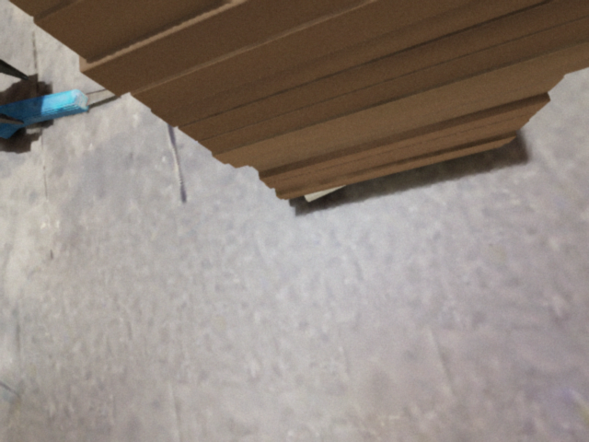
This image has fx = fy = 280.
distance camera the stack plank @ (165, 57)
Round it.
7 centimetres
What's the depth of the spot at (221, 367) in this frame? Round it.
24 centimetres
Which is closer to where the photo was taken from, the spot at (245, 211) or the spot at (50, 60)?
the spot at (245, 211)
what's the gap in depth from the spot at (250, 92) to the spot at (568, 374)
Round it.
9 centimetres
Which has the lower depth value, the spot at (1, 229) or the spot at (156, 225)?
the spot at (156, 225)
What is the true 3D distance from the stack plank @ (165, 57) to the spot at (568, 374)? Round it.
28 centimetres
